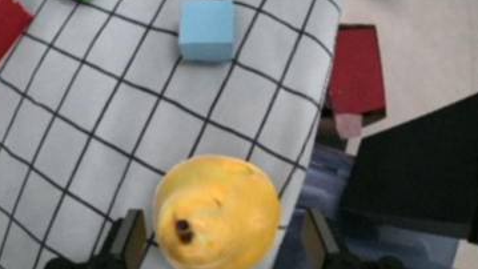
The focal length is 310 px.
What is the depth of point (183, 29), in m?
0.199
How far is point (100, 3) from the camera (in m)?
0.244
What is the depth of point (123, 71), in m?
0.228
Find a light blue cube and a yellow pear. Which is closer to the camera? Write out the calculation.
Light blue cube: at (199, 29), depth ≈ 19.9 cm
Yellow pear: at (221, 200), depth ≈ 13.1 cm
Comparison: 13.1 < 19.9
Closer: yellow pear
